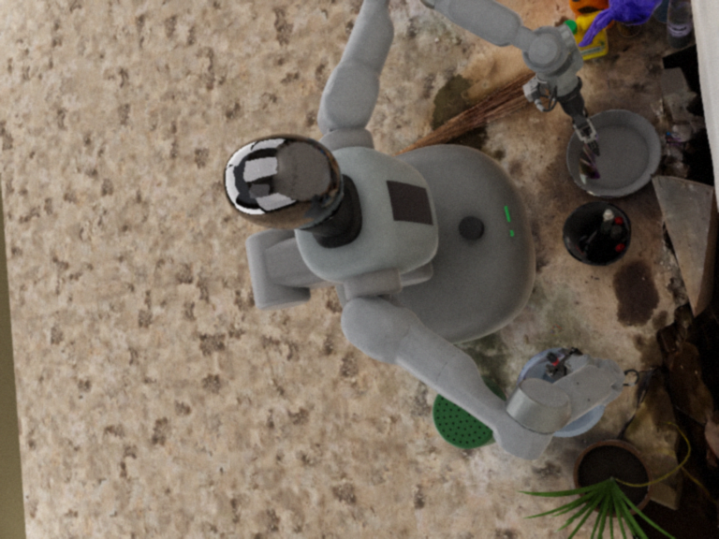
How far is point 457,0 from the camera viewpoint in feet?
4.429

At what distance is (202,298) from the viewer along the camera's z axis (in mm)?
2405

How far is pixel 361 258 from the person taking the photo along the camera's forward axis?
4.012 feet

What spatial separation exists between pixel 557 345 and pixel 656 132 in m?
0.630

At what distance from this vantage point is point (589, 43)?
1696 millimetres

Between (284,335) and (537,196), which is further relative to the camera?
(284,335)

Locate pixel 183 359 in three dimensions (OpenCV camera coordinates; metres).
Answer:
(-0.646, 0.333, 2.425)

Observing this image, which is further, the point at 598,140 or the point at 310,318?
the point at 310,318

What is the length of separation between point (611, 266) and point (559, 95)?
0.591 m

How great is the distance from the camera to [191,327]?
7.937 ft

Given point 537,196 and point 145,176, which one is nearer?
point 537,196

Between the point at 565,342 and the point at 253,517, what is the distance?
3.982 ft

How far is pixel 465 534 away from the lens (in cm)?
194.0

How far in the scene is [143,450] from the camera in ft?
8.144

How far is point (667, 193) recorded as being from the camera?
1.609 m

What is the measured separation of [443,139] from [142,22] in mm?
1397

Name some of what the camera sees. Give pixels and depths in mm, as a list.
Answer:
- brown pot (588, 484): 1683 mm
- grey wedge (691, 211): 1582 mm

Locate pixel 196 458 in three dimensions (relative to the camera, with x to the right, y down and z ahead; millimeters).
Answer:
(-589, 684, 2376)
